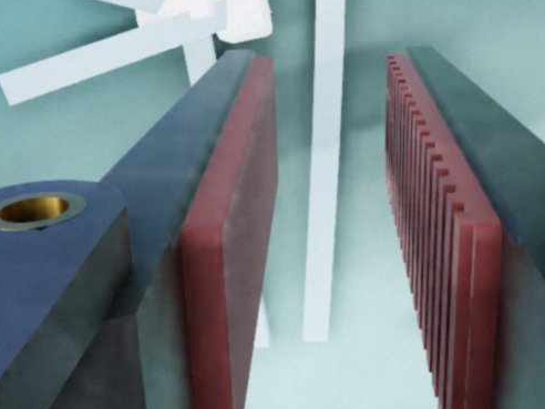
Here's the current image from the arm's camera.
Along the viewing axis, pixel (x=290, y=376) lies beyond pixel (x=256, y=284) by 6.6 centimetres.
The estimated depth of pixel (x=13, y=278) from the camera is 3.8 centimetres.
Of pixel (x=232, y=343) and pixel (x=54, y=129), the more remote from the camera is pixel (x=54, y=129).
